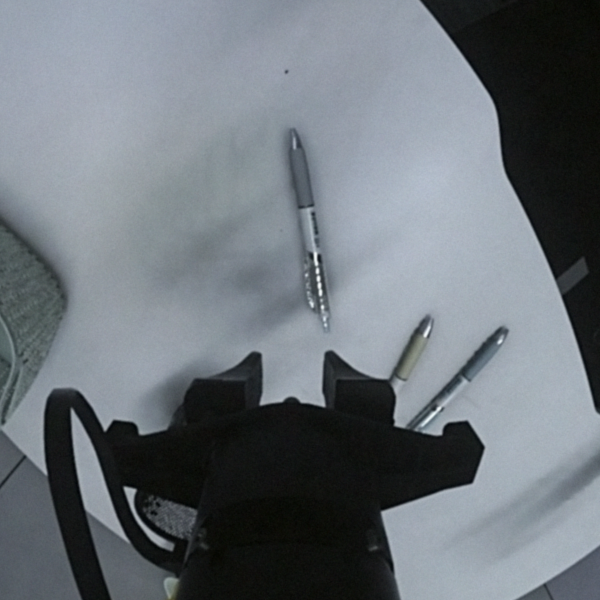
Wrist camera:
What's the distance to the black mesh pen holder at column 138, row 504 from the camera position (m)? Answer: 0.22 meters
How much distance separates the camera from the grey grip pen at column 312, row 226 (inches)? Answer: 10 inches
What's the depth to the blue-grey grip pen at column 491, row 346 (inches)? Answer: 11 inches
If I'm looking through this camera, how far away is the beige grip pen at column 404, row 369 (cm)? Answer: 29 centimeters
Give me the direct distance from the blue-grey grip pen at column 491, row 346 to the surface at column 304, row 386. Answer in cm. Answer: 16 centimeters
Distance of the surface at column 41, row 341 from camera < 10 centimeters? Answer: no
